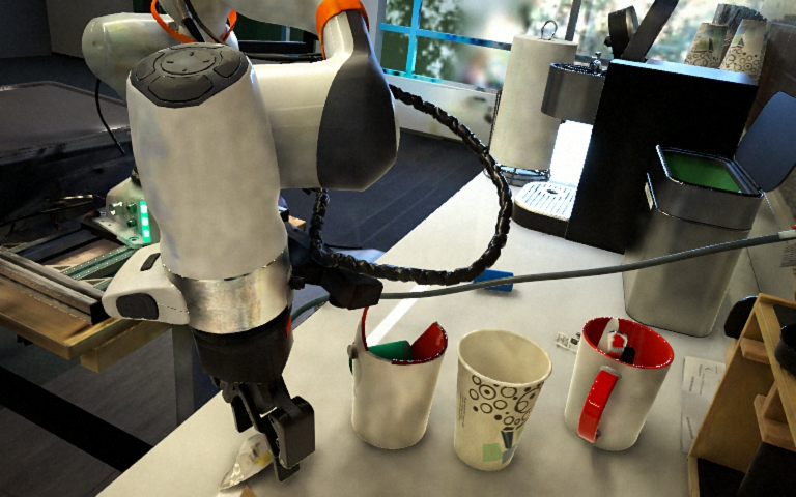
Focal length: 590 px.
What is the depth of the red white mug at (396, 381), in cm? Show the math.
Actual span ≈ 7.5 cm
Edges: (361, 372), (435, 391)
Span in the image = √((435 − 361)² + (391 − 372)²) = 76 px
Depth = focal length × actual span / span in the image = 590 × 7.5 / 76 = 58.2 cm
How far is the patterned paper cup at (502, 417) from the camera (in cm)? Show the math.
Actual span ≈ 13.2 cm
Edges: (501, 468), (504, 330)
Span in the image = √((504 − 501)² + (468 − 330)²) = 138 px
Depth = focal length × actual span / span in the image = 590 × 13.2 / 138 = 56.4 cm
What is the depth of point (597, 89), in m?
1.086
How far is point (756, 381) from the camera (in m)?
0.556
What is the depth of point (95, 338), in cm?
89.7
